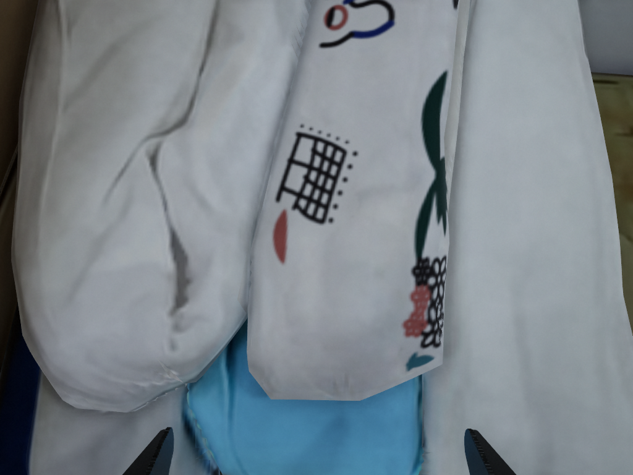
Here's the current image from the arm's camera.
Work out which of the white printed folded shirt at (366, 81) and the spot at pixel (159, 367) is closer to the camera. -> spot at pixel (159, 367)
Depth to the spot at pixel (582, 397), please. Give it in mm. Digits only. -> 199
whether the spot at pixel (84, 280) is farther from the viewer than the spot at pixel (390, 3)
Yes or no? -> No.
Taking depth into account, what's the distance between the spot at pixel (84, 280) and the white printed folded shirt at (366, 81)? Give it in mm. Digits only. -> 113
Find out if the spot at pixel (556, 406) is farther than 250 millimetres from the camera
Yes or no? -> No.
